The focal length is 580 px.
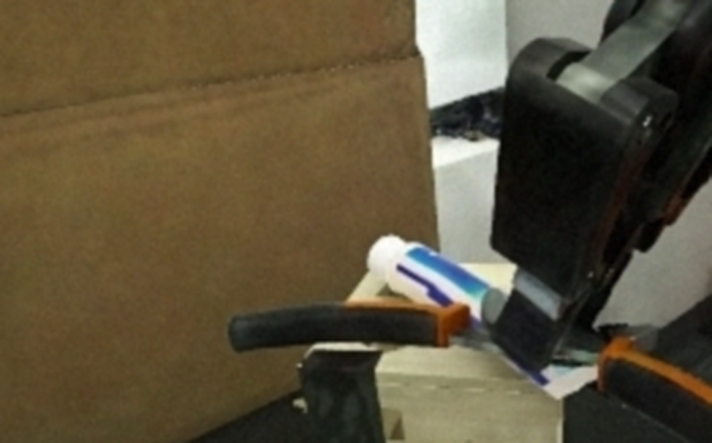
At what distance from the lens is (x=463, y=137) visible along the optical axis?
1347 mm

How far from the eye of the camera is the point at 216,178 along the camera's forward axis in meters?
0.46

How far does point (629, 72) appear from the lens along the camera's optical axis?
0.10 metres

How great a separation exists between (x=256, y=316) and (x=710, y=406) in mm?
158

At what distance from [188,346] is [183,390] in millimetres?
38

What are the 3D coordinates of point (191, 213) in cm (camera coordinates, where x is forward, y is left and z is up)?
(45.3, 11.5, 0.3)

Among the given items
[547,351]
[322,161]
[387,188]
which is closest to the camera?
[547,351]

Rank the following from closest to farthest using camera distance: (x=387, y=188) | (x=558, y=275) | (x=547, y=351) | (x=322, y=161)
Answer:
(x=558, y=275)
(x=547, y=351)
(x=322, y=161)
(x=387, y=188)

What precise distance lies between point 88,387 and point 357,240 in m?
0.23

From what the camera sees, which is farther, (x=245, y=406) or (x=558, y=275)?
(x=245, y=406)

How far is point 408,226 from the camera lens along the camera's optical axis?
55.7 centimetres

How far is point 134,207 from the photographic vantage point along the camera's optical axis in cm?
43.3

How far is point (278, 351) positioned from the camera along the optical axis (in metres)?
0.52

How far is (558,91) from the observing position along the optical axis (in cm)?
10.1

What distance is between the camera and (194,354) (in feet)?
1.57

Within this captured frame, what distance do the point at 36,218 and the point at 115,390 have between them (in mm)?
137

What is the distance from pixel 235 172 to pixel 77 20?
0.13 metres

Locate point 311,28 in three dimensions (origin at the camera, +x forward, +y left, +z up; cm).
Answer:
(46.5, 2.8, 14.1)

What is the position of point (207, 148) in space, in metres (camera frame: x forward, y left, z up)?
(0.448, 0.101, 0.049)

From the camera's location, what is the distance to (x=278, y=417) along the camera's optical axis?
0.51m

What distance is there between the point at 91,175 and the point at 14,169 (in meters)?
0.04

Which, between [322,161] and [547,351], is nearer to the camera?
[547,351]
